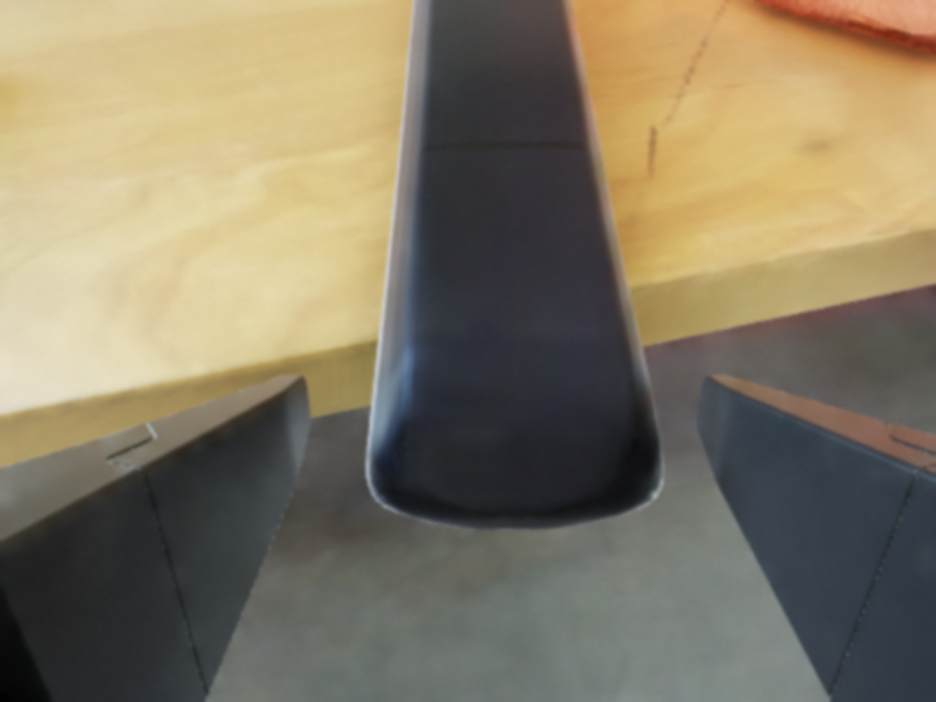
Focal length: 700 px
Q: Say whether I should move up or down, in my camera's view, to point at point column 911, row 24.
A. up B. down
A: A
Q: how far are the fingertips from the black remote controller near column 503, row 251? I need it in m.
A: 0.026 meters
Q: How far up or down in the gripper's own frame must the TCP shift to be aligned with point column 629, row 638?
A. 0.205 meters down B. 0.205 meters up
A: A
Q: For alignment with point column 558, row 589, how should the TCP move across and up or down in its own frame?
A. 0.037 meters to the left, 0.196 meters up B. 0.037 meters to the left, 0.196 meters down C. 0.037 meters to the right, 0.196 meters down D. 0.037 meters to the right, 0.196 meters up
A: C
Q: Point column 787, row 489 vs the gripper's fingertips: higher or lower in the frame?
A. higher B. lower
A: B
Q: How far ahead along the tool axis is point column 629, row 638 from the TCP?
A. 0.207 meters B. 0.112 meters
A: B
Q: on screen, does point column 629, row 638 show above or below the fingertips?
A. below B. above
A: A
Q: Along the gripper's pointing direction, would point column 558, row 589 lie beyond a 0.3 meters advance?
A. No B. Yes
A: A
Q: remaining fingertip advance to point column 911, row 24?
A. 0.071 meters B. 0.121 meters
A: B
